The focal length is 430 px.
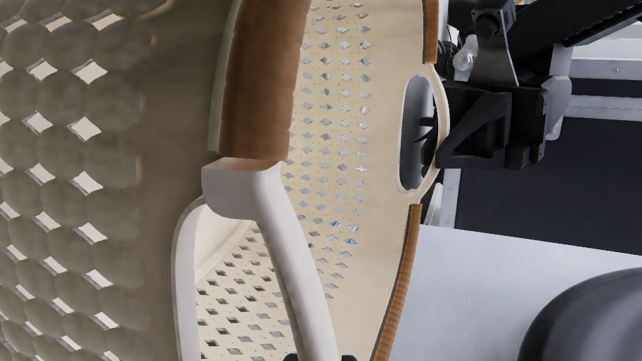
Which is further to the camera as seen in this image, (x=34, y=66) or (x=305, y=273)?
(x=34, y=66)

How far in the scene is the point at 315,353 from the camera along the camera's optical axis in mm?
76

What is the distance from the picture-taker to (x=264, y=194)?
7.5 centimetres

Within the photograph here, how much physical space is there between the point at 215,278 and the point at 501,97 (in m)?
0.27

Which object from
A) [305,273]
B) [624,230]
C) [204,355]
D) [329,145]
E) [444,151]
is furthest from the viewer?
[624,230]

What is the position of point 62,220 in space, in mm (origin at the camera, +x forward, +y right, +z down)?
(109, -65, 10)

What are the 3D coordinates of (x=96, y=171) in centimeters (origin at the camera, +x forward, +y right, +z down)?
(10.0, -5.2, -0.2)

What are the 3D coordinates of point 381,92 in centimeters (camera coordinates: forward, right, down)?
(34.1, 4.8, -7.0)

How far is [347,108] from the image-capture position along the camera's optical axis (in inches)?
26.67

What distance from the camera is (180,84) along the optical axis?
0.09 meters

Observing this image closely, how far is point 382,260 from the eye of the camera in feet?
1.15

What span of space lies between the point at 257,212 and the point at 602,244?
1.17 m

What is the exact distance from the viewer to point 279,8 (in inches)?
2.97

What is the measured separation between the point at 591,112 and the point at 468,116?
749 mm

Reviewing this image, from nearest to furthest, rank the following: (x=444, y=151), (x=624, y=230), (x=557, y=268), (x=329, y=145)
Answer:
(x=444, y=151)
(x=329, y=145)
(x=557, y=268)
(x=624, y=230)

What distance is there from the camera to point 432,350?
0.33 meters

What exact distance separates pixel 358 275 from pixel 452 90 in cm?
18.3

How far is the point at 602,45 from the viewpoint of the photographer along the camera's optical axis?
49.34 inches

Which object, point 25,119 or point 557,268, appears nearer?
point 25,119

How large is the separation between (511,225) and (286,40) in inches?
44.07

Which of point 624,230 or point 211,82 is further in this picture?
point 624,230

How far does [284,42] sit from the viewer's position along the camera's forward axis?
75 mm

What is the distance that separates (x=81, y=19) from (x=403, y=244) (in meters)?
0.30
